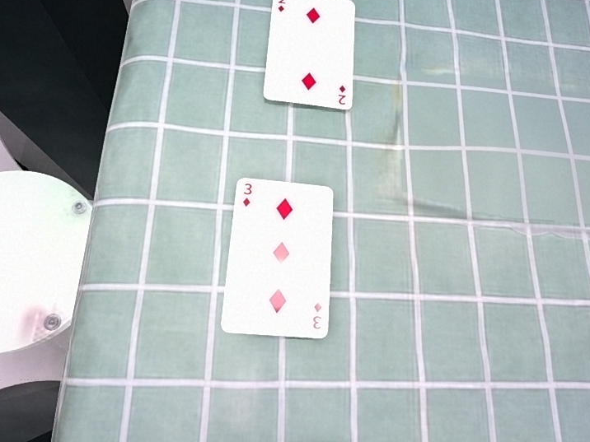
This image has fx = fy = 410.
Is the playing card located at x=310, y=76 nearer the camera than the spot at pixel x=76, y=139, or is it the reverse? The playing card located at x=310, y=76.
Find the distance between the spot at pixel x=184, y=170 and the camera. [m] About 0.240 m.
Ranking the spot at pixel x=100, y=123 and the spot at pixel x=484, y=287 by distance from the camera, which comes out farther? The spot at pixel x=100, y=123.
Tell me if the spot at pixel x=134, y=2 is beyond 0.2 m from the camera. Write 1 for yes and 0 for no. 1
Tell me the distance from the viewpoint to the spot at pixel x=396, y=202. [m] About 0.253 m.
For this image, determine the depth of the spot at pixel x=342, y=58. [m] About 0.270 m.
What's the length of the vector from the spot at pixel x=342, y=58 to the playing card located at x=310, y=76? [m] About 0.027 m.
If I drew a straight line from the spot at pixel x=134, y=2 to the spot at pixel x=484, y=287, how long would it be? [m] About 0.293 m.
